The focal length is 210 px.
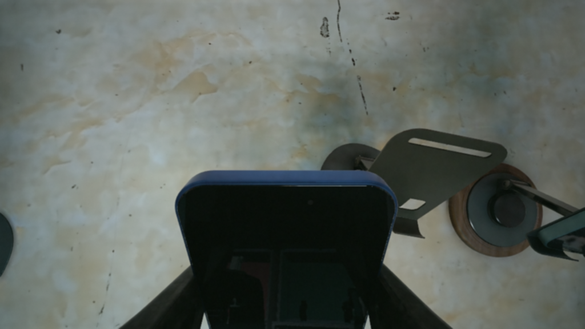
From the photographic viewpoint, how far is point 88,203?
19.9 cm

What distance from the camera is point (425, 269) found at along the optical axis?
0.212m

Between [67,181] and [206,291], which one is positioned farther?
[67,181]

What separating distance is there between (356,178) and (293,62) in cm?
19.0

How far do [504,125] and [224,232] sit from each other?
300 millimetres

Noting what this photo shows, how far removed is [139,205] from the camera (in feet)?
0.661

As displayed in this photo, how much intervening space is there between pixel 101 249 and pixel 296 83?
0.243 meters

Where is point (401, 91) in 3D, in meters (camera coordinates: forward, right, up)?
(0.224, 0.114, 0.077)

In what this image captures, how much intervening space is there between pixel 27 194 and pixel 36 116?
0.073m

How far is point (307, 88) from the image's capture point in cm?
21.9

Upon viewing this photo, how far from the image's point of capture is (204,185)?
0.208 feet

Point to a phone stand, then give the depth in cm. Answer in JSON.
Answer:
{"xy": [487, 203], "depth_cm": 20.8}

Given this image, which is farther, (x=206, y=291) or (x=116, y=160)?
(x=116, y=160)

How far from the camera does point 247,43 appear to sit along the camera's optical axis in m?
0.219

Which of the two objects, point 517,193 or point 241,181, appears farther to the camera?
point 517,193

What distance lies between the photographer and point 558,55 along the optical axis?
0.237 meters

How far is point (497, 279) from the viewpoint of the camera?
0.706ft

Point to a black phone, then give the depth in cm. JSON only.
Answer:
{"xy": [291, 272], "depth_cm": 8.0}

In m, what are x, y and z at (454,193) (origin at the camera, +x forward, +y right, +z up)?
(0.131, 0.099, -0.018)
